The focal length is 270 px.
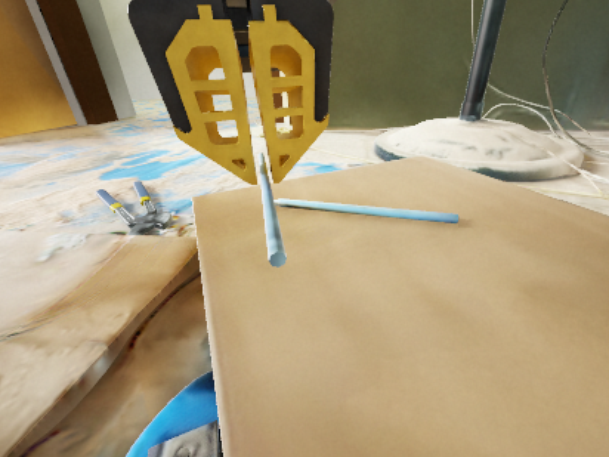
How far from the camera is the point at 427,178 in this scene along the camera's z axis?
28.5 centimetres

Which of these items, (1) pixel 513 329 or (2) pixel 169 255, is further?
(2) pixel 169 255

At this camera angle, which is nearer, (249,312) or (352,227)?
(249,312)

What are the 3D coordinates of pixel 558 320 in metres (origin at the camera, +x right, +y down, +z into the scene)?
(0.118, 0.042, 0.119)

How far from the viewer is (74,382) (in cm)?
16.7

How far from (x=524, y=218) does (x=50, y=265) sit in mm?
402

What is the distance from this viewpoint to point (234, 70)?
89mm

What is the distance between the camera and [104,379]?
0.181 m

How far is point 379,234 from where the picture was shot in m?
0.194

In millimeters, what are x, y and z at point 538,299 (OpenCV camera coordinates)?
(120, 36, 130)

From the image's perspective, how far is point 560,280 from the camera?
14.0 cm

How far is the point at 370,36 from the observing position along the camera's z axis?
2.325ft

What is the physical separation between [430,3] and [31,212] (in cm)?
92.2

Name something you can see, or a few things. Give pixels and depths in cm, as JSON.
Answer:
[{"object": "light blue rod", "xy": [392, 212], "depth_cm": 21.0}, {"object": "blue handled pliers", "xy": [164, 218], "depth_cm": 35.8}]

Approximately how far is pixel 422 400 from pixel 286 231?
0.136m

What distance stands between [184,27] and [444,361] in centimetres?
14.7

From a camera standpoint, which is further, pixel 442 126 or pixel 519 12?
pixel 519 12

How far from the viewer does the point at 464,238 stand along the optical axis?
0.594 ft
